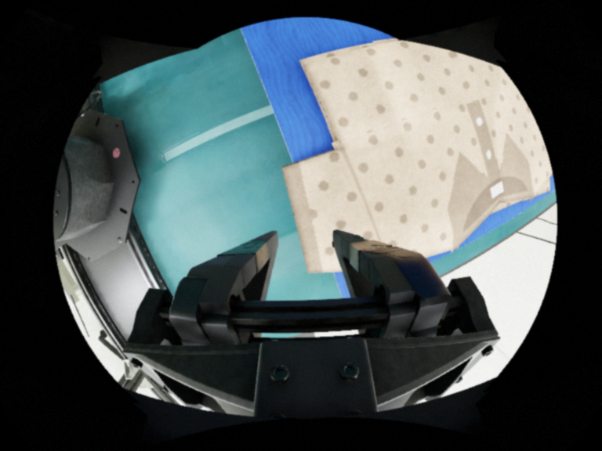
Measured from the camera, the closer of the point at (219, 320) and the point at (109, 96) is the point at (219, 320).
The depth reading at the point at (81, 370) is 0.9 centimetres.
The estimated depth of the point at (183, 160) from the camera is 27.6 centimetres.
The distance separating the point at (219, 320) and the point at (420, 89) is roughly 23.3 centimetres.
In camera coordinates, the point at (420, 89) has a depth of 17.7 centimetres.
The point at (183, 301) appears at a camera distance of 8.3 centimetres.
